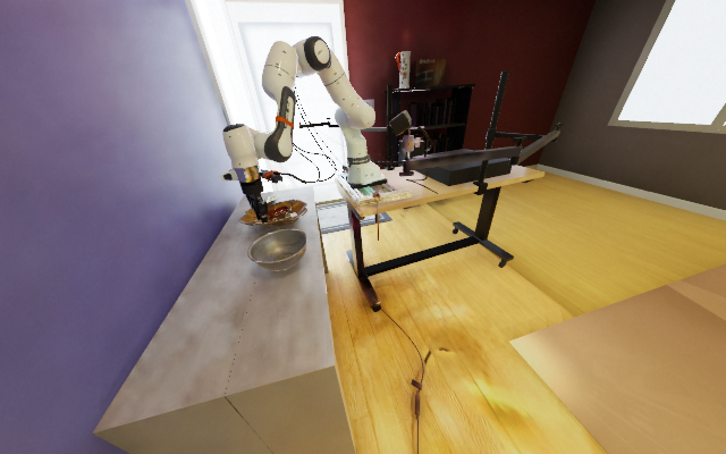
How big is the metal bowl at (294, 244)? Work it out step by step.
Physical span ≈ 19.4 cm
Opposite edges: (248, 250), (305, 250)
Span in pixels = 305 - 248 = 57 px
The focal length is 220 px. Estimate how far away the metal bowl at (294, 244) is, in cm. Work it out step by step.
Distance = focal length * physical span / span in pixels = 220 * 19.4 / 57 = 74.9 cm
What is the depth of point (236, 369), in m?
0.473
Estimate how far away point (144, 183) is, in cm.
63.0
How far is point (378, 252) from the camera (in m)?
2.026
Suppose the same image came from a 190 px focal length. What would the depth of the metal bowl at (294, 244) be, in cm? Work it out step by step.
Distance = focal length * physical span / span in pixels = 190 * 19.4 / 57 = 64.7 cm
